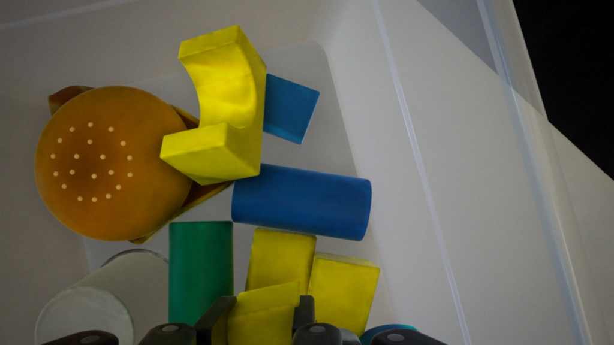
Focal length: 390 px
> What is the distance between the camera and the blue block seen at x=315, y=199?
approximately 171 mm
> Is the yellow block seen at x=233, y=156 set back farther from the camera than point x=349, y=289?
no
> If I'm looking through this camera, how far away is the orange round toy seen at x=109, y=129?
approximately 168 mm
